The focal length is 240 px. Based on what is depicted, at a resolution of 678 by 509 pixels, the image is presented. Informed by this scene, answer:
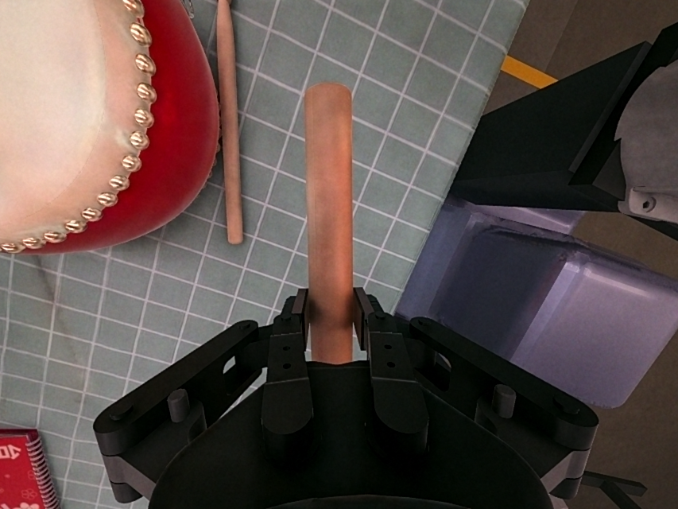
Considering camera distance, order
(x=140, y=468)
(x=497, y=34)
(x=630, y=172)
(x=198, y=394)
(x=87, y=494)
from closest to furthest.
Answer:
(x=140, y=468) < (x=198, y=394) < (x=497, y=34) < (x=630, y=172) < (x=87, y=494)

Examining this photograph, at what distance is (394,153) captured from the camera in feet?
0.884

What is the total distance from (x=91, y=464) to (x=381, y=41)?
2.140 ft

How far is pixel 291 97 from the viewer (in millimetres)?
240

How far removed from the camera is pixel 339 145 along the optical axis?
0.119 metres

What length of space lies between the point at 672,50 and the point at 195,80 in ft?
1.467

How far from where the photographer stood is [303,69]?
236 millimetres

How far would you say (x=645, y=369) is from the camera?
355 millimetres

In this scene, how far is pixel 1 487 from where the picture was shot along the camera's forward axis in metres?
0.289

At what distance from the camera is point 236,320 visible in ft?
0.950

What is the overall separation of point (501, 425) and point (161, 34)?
237 millimetres

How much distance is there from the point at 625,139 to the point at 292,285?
1.273ft

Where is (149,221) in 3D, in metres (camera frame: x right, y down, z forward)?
(-0.152, -0.026, 0.176)

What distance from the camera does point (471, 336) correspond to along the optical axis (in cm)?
39.7

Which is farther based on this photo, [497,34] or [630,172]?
[630,172]

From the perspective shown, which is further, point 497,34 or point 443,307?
point 443,307

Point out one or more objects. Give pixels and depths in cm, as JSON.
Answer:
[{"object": "wooden drumstick", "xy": [227, 99], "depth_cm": 22.0}, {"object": "brown wooden rod", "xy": [335, 199], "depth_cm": 12.4}]

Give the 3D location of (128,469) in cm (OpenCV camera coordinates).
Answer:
(-5.4, 5.4, 5.6)
